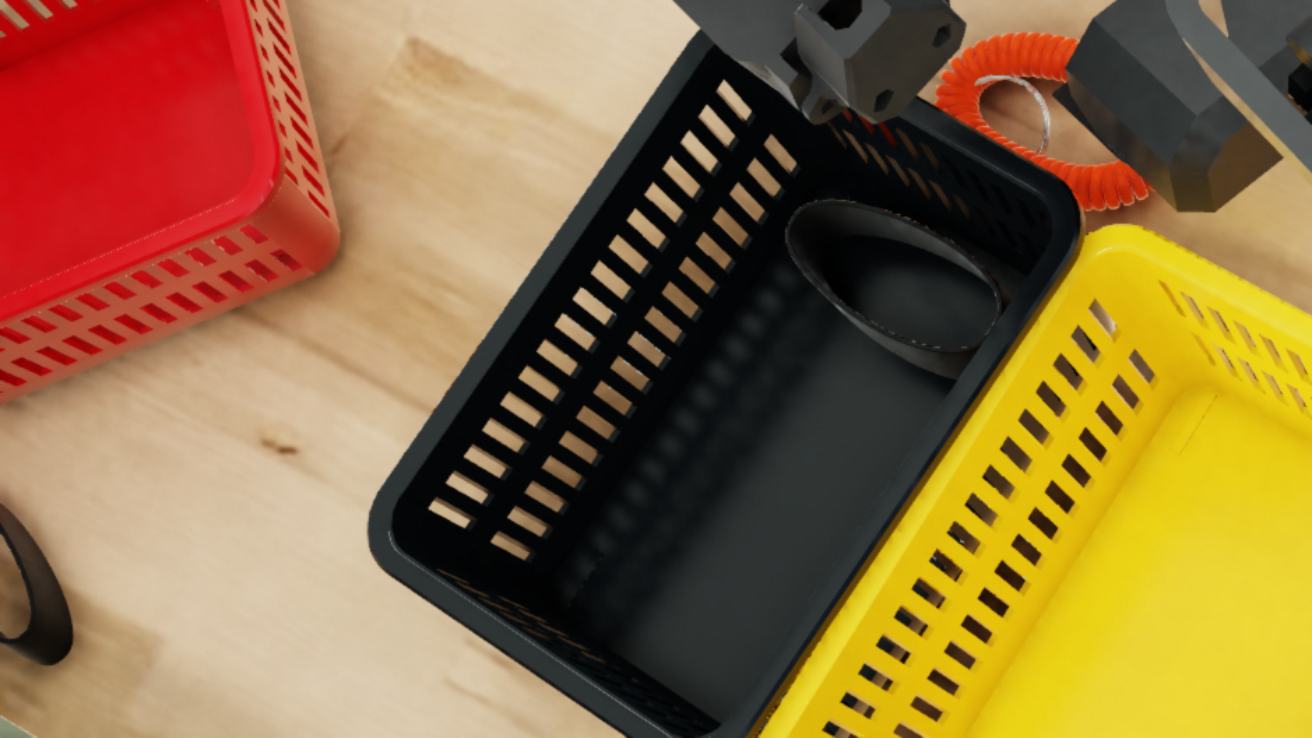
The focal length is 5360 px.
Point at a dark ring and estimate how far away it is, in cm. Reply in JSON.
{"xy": [804, 238], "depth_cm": 123.7}
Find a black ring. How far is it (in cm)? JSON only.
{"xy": [50, 640], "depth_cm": 127.6}
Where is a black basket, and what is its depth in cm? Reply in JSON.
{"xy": [737, 543], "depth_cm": 122.9}
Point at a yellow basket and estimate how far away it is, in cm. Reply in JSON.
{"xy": [1156, 601], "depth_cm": 119.0}
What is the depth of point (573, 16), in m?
1.30
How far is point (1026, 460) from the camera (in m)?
1.20
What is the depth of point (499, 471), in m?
1.26
